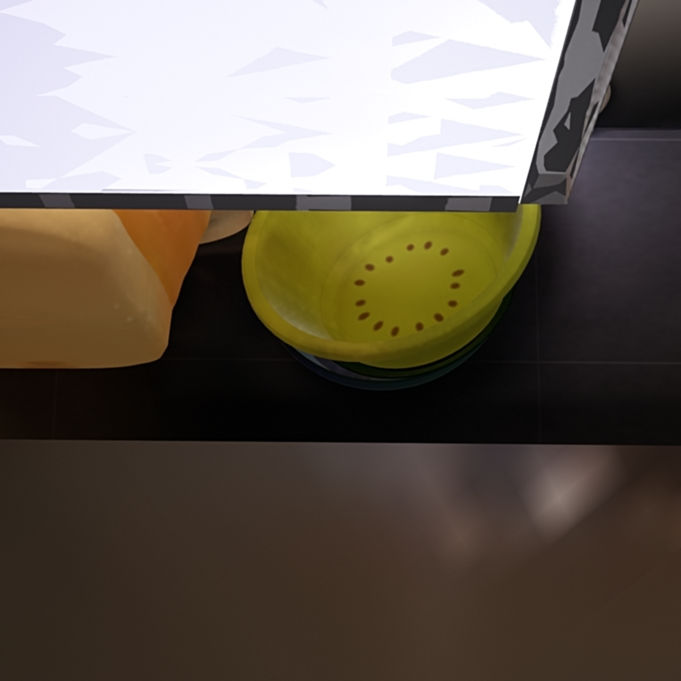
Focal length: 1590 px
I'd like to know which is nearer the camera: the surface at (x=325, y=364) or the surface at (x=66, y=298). Looking at the surface at (x=325, y=364) and the surface at (x=66, y=298), the camera sits closer to the surface at (x=66, y=298).
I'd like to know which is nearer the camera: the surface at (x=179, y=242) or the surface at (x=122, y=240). Looking at the surface at (x=179, y=242) and the surface at (x=122, y=240), the camera sits closer to the surface at (x=122, y=240).
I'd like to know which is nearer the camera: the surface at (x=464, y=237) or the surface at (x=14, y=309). Looking at the surface at (x=464, y=237) and the surface at (x=14, y=309), the camera sits closer to the surface at (x=14, y=309).
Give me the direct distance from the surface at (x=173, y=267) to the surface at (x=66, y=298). The straight-line distance between the surface at (x=173, y=267) and the surface at (x=66, y=298) is 0.28 meters.
